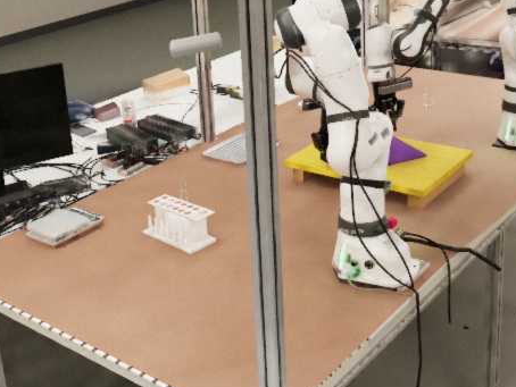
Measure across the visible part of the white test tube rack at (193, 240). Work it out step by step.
True size ~ 13.4 cm
Edges: (173, 246), (188, 202)
Apparent size = sqrt((188 - 173)**2 + (246 - 202)**2) = 46 px
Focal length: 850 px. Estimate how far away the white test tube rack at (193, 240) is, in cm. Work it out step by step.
Depth = focal length * true size / apparent size = 850 * 13.4 / 46 = 247.6 cm
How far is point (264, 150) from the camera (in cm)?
143.5
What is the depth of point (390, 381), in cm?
290.0
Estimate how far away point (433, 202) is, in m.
2.55
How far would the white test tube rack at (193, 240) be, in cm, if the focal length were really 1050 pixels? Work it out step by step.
Depth = focal length * true size / apparent size = 1050 * 13.4 / 46 = 305.9 cm
